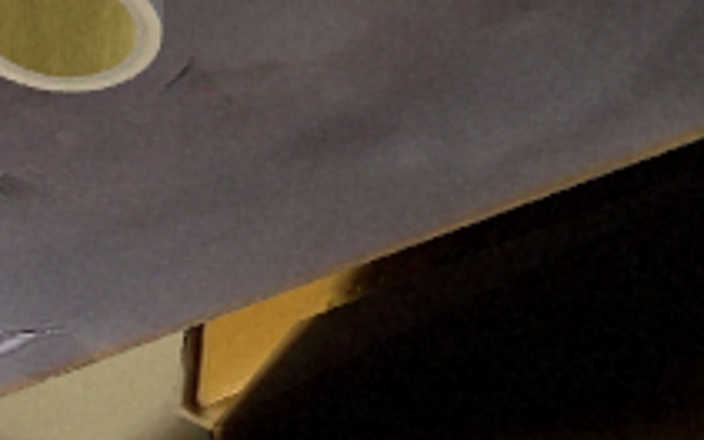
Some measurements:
i need the depth for pixel (485,268) -> 757mm
Straight-line distance, pixel (545,415) to pixel (485,268)? -> 136mm
Estimate depth: pixel (618,395). -> 616mm
